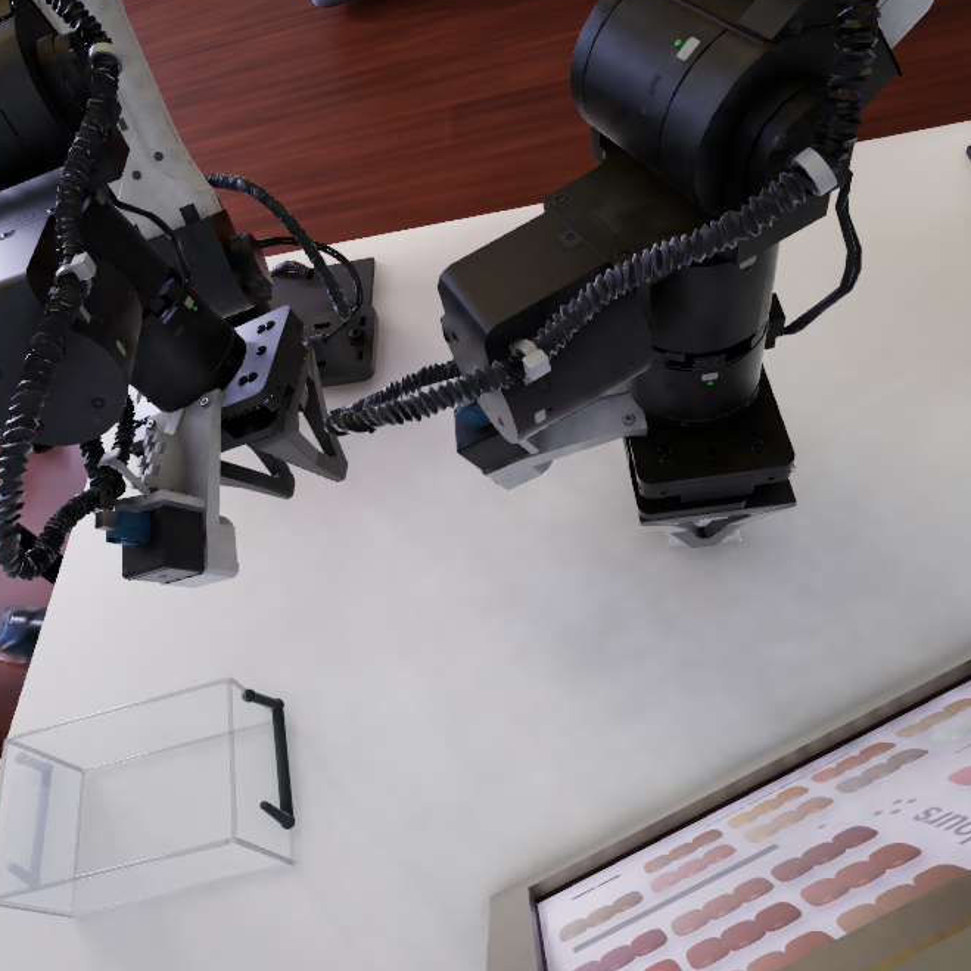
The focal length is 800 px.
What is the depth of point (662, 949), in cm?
25.5
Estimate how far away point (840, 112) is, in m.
0.206
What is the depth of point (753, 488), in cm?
36.6
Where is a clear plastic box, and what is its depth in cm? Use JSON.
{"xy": [143, 774], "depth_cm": 48.0}
